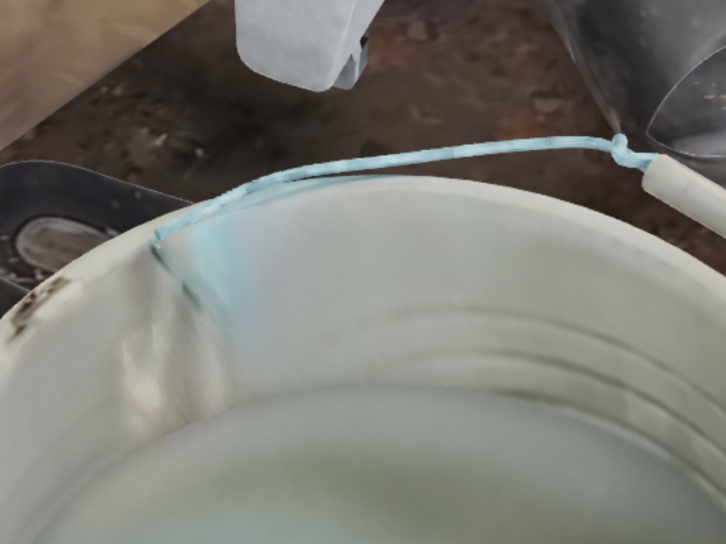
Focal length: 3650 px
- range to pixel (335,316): 4.3 feet
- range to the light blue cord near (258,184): 4.2 feet
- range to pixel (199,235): 4.2 feet
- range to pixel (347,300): 4.3 feet
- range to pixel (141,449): 4.3 feet
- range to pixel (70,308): 4.1 feet
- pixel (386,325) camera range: 4.3 feet
